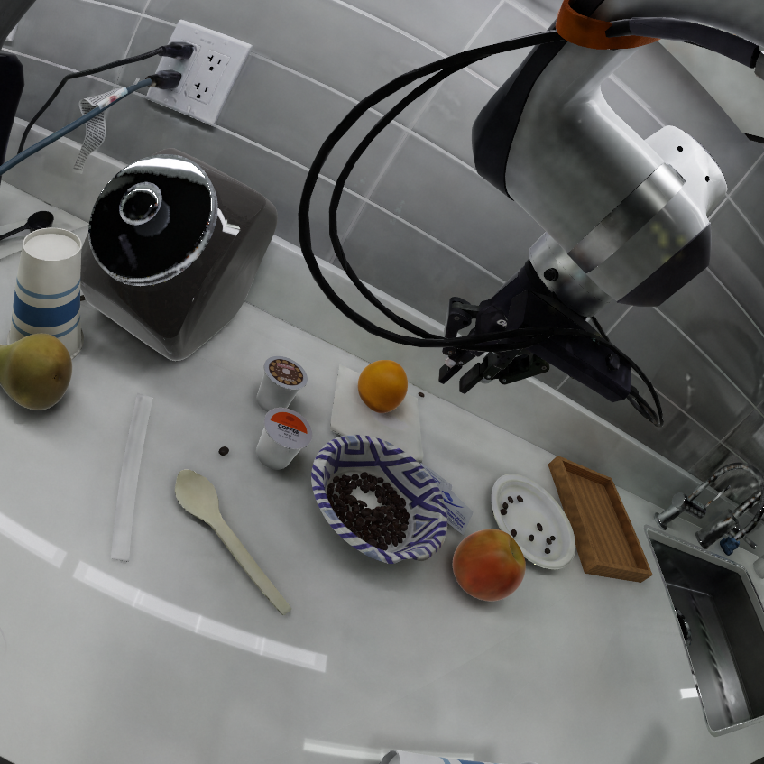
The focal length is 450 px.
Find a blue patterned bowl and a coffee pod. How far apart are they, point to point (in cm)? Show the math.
Blue patterned bowl: pixel (420, 524), depth: about 45.5 cm
Coffee pod: pixel (277, 442), depth: about 38.2 cm
Difference in the image plane: about 15.7 cm
Depth difference = 45.5 - 38.2 = 7.3 cm
Distance = sqrt(difference in the image plane^2 + depth difference^2) = sqrt(15.7^2 + 7.3^2) = 17.3 cm
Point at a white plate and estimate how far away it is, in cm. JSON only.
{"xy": [562, 553], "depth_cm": 56.1}
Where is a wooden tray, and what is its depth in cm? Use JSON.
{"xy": [575, 511], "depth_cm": 63.1}
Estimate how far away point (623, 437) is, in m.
0.746
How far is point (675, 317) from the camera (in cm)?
62.2
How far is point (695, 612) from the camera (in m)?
0.900
